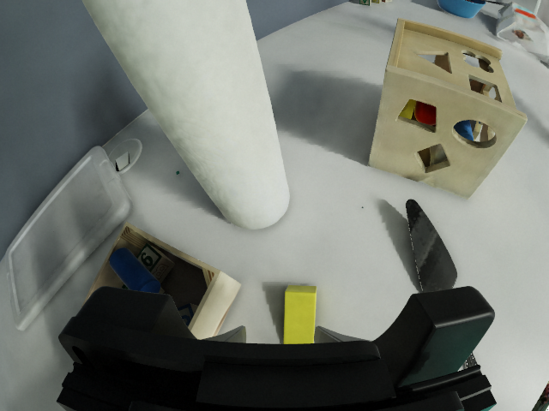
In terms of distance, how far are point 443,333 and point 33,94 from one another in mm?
521

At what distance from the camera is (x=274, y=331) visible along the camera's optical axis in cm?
24.3

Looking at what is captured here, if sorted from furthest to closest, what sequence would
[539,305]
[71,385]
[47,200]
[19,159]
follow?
[47,200] > [19,159] > [539,305] > [71,385]

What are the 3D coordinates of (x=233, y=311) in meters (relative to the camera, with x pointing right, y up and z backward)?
(-0.042, -0.110, -0.259)

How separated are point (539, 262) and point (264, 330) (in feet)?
1.153

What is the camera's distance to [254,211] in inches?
10.28

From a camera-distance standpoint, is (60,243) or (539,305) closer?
(539,305)

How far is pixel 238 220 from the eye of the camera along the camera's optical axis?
280mm

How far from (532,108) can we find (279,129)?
0.509 meters

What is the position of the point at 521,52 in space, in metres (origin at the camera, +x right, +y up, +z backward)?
(0.673, 0.418, -0.410)

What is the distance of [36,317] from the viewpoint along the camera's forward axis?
284 millimetres

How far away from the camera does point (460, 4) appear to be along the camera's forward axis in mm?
458

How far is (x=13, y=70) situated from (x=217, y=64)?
399mm

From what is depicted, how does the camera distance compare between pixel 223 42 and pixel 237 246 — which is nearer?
pixel 223 42

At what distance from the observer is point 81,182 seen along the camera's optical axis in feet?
1.249

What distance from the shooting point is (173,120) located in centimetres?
15.2

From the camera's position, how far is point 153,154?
39.0cm
